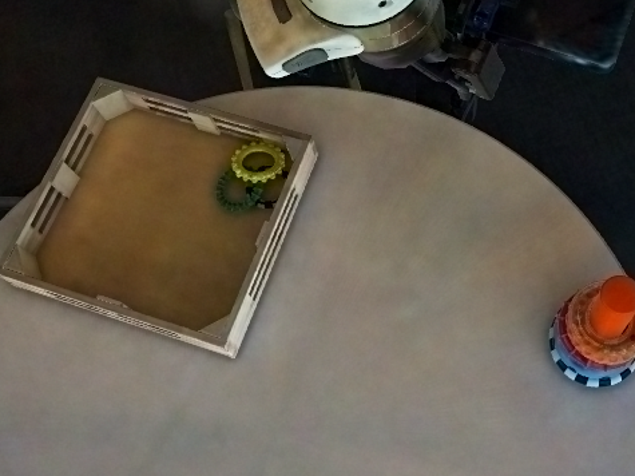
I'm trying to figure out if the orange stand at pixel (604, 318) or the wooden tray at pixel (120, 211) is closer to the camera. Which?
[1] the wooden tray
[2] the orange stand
[2]
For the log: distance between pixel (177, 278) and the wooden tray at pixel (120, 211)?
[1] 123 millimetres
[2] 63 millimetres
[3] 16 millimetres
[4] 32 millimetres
[1]
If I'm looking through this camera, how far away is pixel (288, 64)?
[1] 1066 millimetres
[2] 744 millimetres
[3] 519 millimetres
[3]
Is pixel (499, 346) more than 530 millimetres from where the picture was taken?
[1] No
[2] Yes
[2]
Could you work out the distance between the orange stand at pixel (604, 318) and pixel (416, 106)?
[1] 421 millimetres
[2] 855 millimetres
[1]
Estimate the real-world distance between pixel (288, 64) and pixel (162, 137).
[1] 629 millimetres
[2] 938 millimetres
[1]
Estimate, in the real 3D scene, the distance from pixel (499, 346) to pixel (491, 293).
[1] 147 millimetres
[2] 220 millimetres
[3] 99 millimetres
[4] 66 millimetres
[4]
